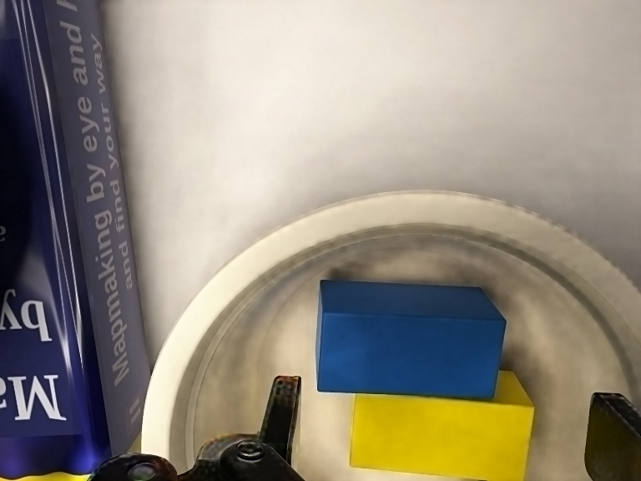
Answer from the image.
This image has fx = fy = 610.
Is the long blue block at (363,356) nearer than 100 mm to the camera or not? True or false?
False
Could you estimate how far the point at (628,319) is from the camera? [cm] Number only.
16.2
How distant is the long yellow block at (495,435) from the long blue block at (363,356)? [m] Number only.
0.051
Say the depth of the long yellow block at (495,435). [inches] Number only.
7.8
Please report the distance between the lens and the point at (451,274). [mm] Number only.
221
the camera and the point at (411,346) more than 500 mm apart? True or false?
False
